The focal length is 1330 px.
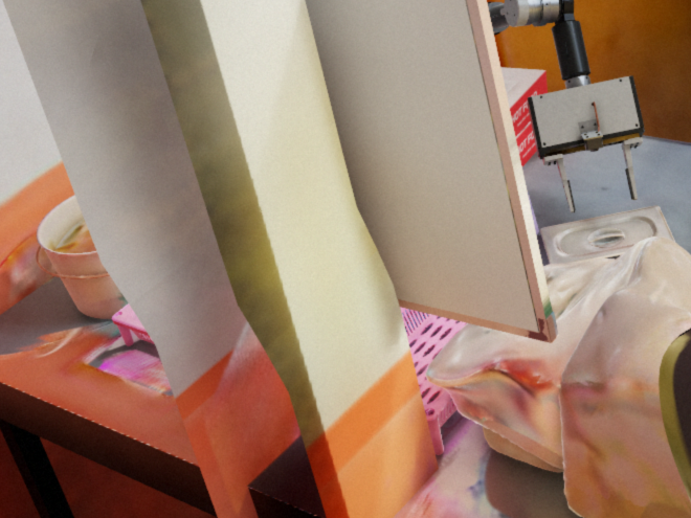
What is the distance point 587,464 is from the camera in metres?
1.444

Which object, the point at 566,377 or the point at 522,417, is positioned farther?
the point at 522,417

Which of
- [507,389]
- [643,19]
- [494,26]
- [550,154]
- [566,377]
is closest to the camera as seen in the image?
[566,377]

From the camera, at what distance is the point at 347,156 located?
1.407m

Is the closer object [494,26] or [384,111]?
[384,111]

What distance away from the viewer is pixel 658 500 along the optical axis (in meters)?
1.394

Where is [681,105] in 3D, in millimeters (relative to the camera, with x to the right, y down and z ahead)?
(708, -325, 2812)

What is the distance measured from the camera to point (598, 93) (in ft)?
6.281

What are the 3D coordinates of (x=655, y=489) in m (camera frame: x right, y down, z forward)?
(0.324, 0.240, 1.391)

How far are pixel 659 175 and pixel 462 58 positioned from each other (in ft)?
3.095

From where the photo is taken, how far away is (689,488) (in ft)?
3.849

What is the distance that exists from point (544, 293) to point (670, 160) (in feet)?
2.786

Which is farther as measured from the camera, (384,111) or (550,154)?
(550,154)

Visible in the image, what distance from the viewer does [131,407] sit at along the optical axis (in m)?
1.872

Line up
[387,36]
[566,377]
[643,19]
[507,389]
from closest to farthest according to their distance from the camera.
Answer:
1. [387,36]
2. [566,377]
3. [507,389]
4. [643,19]

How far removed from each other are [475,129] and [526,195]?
0.085 m

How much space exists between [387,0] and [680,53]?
164.1cm

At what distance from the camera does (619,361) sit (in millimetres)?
1380

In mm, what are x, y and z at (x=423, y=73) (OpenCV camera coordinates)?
(75, -177, 1271)

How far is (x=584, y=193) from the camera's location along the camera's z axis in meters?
2.093

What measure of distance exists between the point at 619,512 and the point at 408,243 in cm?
36.9

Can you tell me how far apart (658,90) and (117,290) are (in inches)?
53.09

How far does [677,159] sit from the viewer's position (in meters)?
2.117
